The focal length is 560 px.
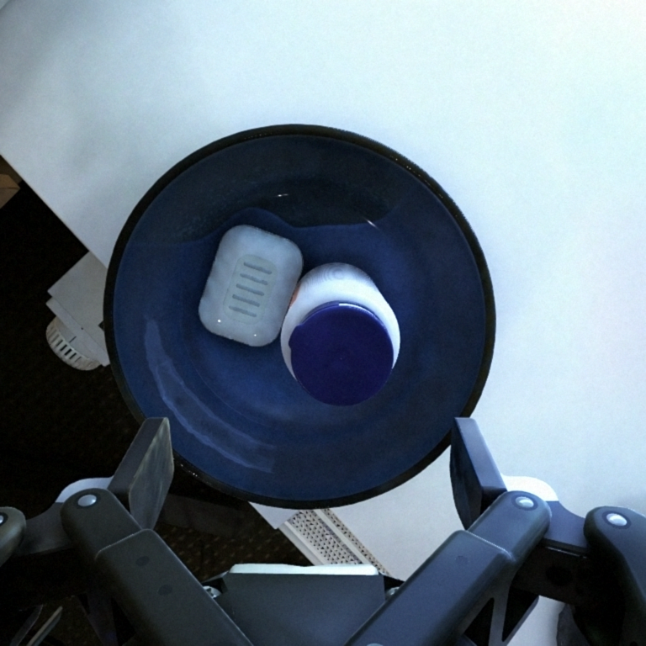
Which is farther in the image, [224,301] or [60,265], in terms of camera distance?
[60,265]

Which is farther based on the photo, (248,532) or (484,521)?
(248,532)

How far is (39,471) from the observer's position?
111.4 centimetres

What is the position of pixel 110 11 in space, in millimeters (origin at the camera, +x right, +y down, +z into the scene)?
(-115, -168, 303)

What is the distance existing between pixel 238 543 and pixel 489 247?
1075mm

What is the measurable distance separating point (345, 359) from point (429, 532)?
19.4 cm

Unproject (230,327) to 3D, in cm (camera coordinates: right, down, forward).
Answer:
(-4.9, 0.2, 29.6)

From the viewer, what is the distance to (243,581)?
0.362ft

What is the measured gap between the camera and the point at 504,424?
0.340 meters

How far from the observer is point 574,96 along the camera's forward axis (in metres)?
0.306

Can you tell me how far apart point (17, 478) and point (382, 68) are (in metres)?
1.127

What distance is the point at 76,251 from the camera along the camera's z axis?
1.095 m

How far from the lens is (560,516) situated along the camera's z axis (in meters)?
0.132

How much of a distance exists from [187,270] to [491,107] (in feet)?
0.620

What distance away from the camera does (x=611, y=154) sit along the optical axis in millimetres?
311

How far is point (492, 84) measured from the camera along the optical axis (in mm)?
306

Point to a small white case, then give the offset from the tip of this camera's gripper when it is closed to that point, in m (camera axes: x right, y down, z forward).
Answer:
(239, 299), offset (-0.040, -0.046, 0.103)

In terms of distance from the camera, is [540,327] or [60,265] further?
[60,265]
